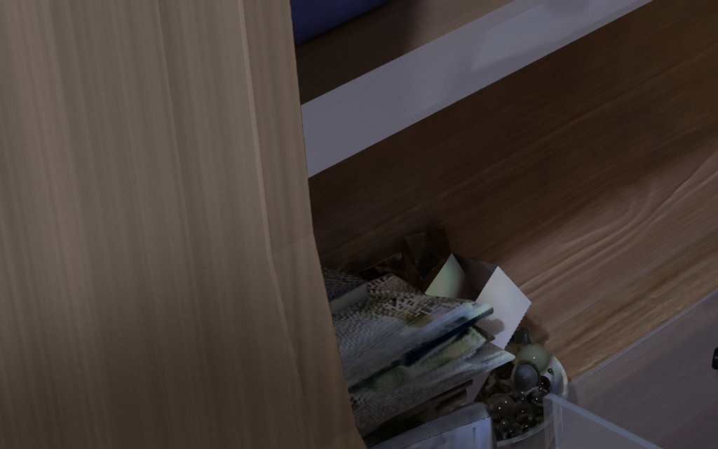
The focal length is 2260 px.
Operator: For this photo, is the point at (x=114, y=149) or the point at (x=425, y=251) closer to the camera? Reply in plain English.
Robot: For the point at (x=114, y=149) versus the point at (x=425, y=251), closer to the camera is the point at (x=114, y=149).
Operator: For this photo, is the point at (x=158, y=88) or the point at (x=515, y=344) closer to the camera? Reply in plain English.
Robot: For the point at (x=158, y=88) versus the point at (x=515, y=344), closer to the camera is the point at (x=158, y=88).
Operator: Camera distance of the point at (x=103, y=211) (centimetres)? Reply in plain English.
Robot: From where the picture was taken, the point at (x=103, y=211) is about 71.7 centimeters away.
Operator: How far does the point at (x=207, y=17) lie from the point of view of this shot (centimetres)? Reply in plain English.
Robot: The point at (x=207, y=17) appears at a camera distance of 62.6 centimeters.
Operator: Guess how far the point at (x=283, y=154) is from the lens. [centimetres] Reply in plain English.
Robot: Along the camera's viewing axis, the point at (x=283, y=154) is 64.2 centimeters out.
Operator: Length of the straight line joining the point at (x=207, y=17) and the point at (x=158, y=88) (centimetres)? Reply in plain English.
Robot: The direct distance between the point at (x=207, y=17) and the point at (x=158, y=88) works out to 4.3 centimeters.
